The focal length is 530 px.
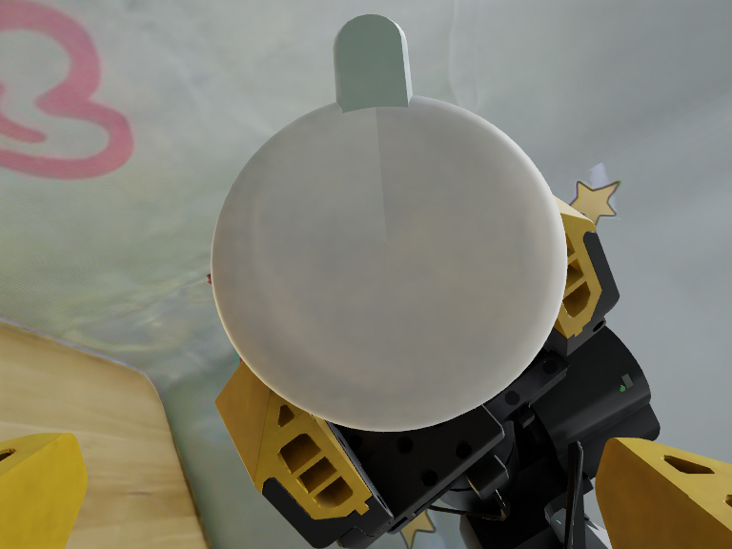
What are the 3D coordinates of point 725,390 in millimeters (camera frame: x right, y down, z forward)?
(380, 122, 561)

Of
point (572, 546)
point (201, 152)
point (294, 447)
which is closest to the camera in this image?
point (294, 447)

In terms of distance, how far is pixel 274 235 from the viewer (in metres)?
0.126

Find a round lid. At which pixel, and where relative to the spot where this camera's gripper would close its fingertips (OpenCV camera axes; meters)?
(386, 196), offset (0.010, -0.052, 0.033)

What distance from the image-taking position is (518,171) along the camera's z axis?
12.8 cm

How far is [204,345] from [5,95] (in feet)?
1.380

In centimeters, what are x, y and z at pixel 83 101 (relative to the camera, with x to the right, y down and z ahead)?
(-16.1, -9.9, 30.2)

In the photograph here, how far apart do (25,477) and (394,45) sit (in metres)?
0.123

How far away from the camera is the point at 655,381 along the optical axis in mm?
572

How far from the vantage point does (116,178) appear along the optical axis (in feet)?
1.167

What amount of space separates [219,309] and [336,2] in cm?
26.8

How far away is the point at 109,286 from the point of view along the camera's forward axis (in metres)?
0.478

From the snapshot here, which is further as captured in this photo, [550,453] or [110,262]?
[110,262]

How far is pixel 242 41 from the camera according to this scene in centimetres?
31.9

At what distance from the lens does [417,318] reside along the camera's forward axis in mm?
120

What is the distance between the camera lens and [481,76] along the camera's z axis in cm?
43.3

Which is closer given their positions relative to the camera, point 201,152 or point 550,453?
point 550,453

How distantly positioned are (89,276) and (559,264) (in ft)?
1.419
